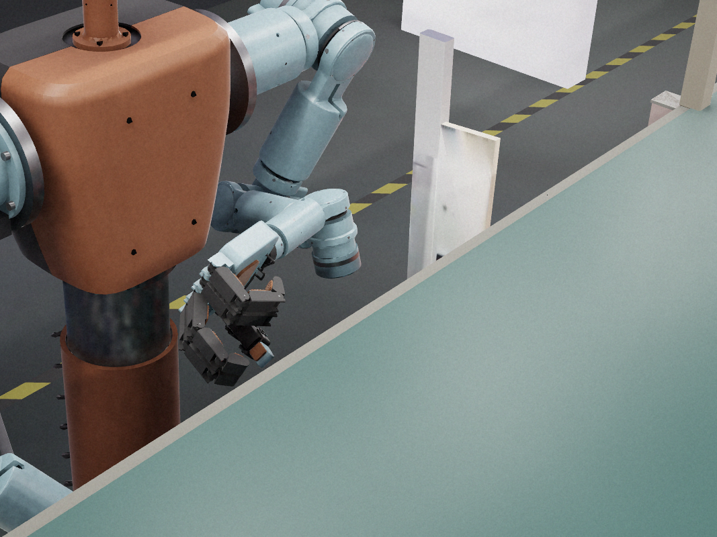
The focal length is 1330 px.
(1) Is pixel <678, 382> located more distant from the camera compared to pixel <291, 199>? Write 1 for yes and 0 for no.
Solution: 0
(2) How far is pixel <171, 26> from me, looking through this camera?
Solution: ~1.60 m
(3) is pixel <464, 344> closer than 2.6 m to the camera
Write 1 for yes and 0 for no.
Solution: 1
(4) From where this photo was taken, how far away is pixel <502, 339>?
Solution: ~1.23 m
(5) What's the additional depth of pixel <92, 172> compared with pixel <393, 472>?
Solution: ~0.43 m
